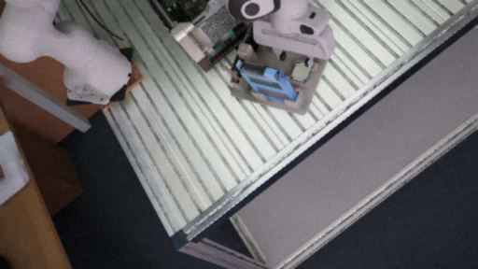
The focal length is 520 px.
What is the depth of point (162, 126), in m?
1.41
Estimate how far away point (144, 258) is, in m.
2.24
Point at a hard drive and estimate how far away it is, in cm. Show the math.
Pixel: (260, 82)
Opposite edges: (242, 75), (294, 88)
Size in pixels = √((294 − 242)² + (88 − 75)²) = 54 px
Physical size ≈ 12.6 cm
Distance = focal length × physical size ÷ size in pixels = 520 × 12.6 ÷ 54 = 121.3 cm
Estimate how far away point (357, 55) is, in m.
1.27
